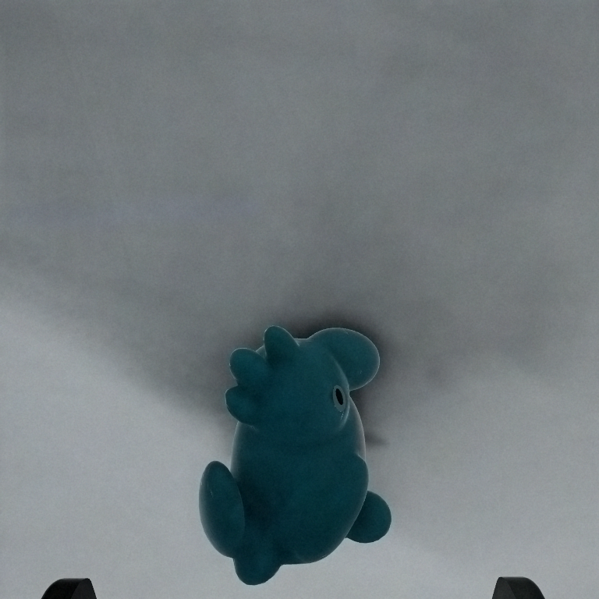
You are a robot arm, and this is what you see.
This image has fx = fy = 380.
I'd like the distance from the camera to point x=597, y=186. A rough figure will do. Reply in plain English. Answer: Roughly 12 centimetres.
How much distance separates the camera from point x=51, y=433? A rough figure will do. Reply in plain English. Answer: Approximately 15 centimetres.
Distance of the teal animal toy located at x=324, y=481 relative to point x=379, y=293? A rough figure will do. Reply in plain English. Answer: About 6 centimetres apart.
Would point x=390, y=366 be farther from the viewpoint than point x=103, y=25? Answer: Yes
